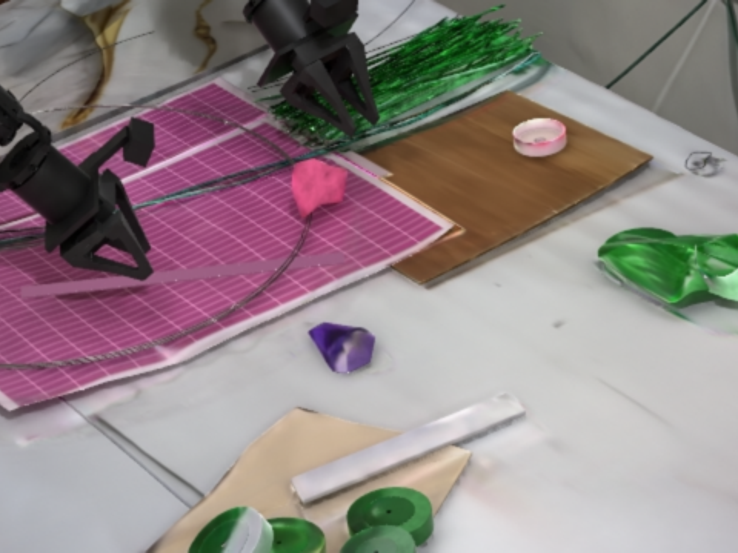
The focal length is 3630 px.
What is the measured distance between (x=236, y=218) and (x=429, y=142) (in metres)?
0.23

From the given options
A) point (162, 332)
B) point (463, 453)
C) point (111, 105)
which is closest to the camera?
point (463, 453)

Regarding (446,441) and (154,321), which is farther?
(154,321)

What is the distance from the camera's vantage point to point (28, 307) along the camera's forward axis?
11.223 ft

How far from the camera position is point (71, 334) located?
11.077 feet

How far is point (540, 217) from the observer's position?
11.412 feet

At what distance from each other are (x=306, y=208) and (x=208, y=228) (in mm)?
101

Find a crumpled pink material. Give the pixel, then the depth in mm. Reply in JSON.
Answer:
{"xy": [308, 186], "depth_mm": 3492}

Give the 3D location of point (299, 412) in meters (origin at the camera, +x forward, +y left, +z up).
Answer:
(3.224, 0.062, -0.121)

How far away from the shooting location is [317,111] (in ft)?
11.68

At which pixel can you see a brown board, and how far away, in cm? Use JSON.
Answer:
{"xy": [437, 155], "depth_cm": 359.8}

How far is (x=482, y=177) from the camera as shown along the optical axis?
139.83 inches

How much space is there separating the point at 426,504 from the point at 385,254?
0.45 metres

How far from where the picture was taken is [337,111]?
3539 mm

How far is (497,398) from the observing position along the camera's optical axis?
3.22m

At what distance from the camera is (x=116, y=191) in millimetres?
3408

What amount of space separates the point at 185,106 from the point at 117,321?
42.4cm

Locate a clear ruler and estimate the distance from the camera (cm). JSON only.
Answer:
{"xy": [220, 271], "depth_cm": 344.2}

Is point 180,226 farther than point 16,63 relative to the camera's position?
No

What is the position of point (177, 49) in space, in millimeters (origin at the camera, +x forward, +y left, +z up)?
(3857, 203, 241)
